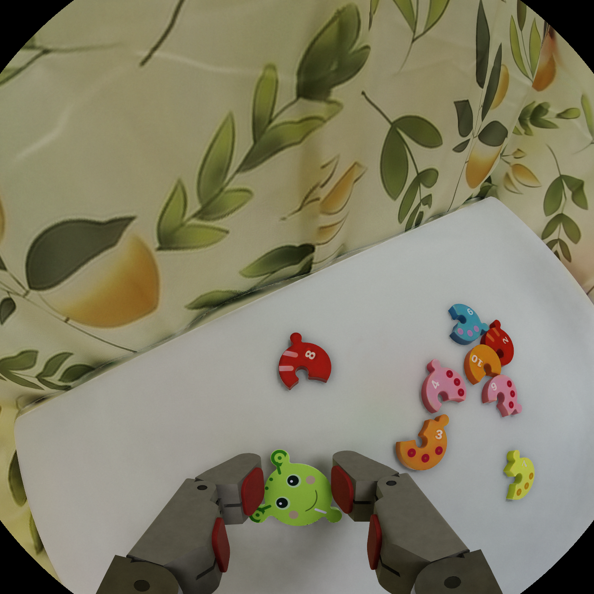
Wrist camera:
Question: Between pixel x=468, y=342 and pixel x=288, y=385, what's the distance (centimeters)? Answer in a sentence.
Answer: The distance is about 21.1 cm.

Question: please estimate depth for pixel x=398, y=514
(in centimeters) Tell me briefly.
Answer: About 8.0 cm.

Question: At what distance from the camera does pixel x=230, y=466 appear (centimeters)? Tell me briefly.
Answer: Somewhere near 14.0 cm.

Question: So is pixel x=288, y=385 further from the camera than 40 cm, would you say?
Answer: nope

Question: camera to pixel x=449, y=389 distance pls
(in centimeters) Answer in a sentence.
Answer: I'd estimate 21.8 cm.

Question: Depth to pixel x=217, y=555, please. (in centimeters) Answer in a sentence.
Answer: Pixel x=217, y=555 sits about 6.8 cm away.

